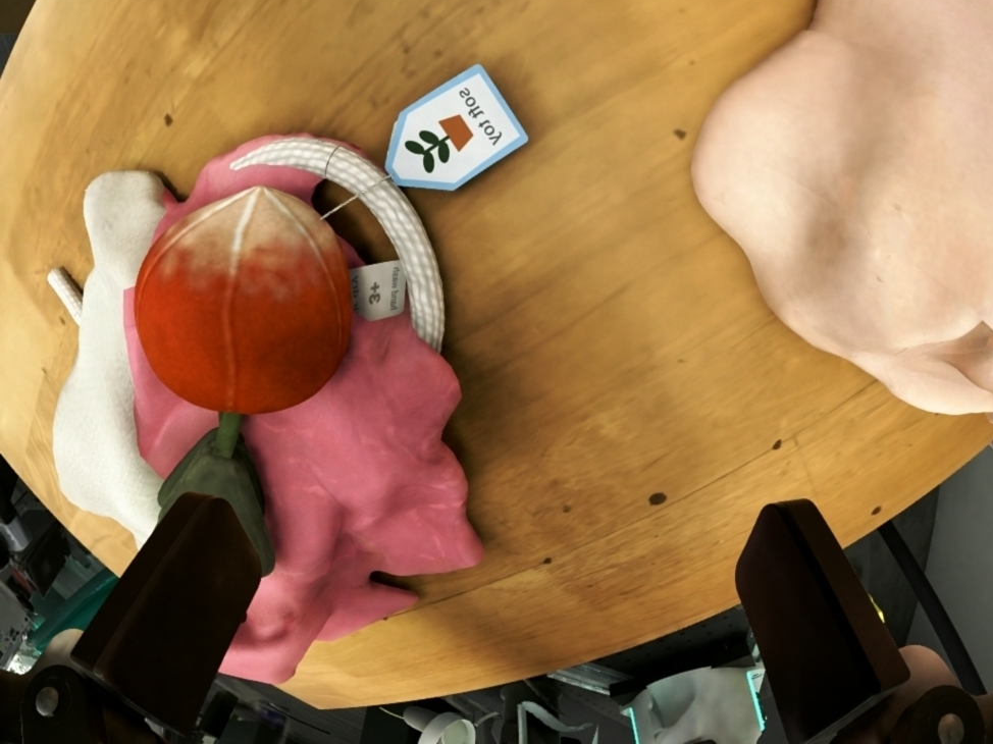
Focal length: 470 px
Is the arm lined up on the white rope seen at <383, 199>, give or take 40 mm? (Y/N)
N
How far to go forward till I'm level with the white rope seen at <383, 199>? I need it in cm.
about 10.1 cm
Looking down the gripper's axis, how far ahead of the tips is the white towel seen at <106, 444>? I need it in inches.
about 2.3 in
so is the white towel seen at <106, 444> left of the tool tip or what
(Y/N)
Y
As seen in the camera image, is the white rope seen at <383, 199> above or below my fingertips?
above
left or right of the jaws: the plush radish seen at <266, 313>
left
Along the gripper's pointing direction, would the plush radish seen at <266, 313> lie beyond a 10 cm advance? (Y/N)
N
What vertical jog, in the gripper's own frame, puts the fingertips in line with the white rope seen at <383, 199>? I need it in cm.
up: 3.6 cm
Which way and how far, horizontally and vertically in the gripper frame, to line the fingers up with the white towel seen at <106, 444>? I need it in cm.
left: 18.6 cm, then down: 5.0 cm
